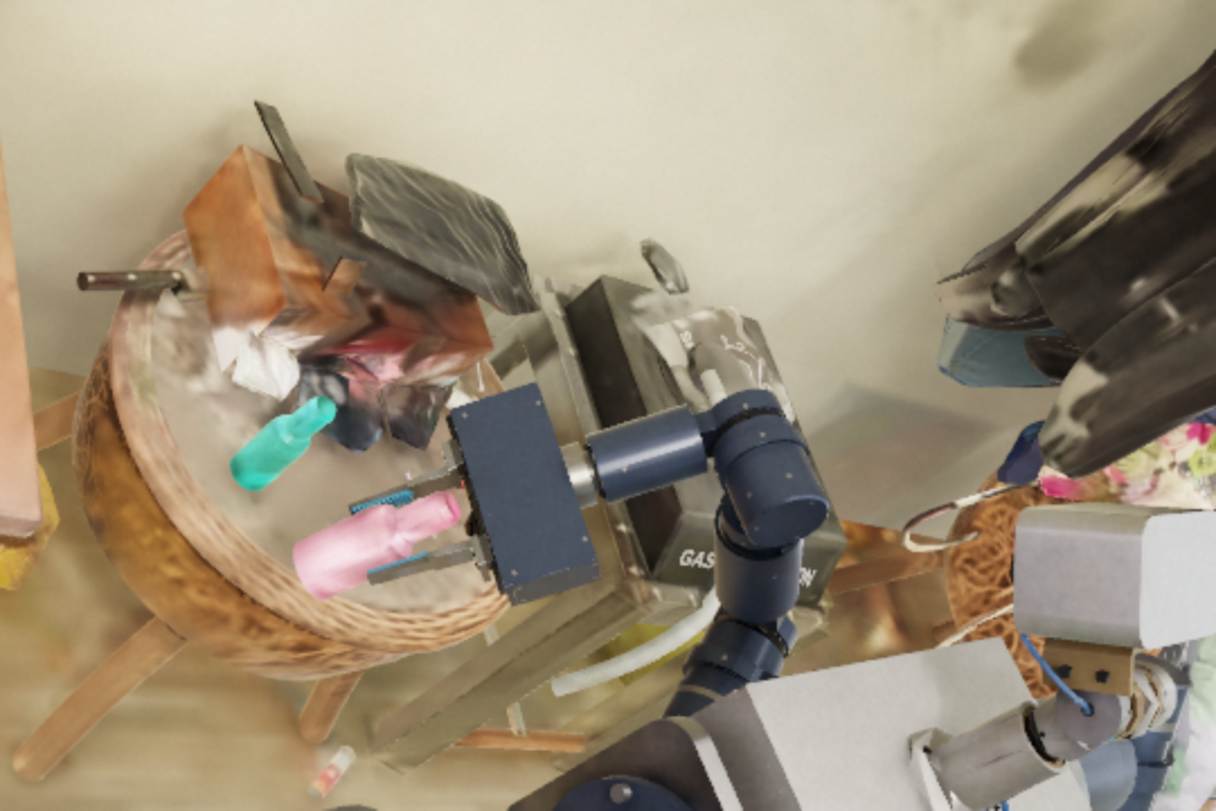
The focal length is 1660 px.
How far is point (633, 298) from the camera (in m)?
2.016
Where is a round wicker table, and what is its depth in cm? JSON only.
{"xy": [194, 571], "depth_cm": 158.5}
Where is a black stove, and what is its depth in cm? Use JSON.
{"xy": [624, 375], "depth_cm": 193.6}
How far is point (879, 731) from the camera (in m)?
0.958
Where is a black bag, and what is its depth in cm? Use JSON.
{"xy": [388, 217], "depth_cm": 160.2}
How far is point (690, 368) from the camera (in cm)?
199.1
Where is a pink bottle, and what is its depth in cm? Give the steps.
Pixel: (377, 526)
Edges: (299, 578), (425, 515)
Apparent size = sqrt((425 - 299)^2 + (578 - 515)^2) = 141 px
Actual size ≈ 11.2 cm
Depth = focal length * actual size / apparent size = 1660 * 11.2 / 141 = 131.9 cm
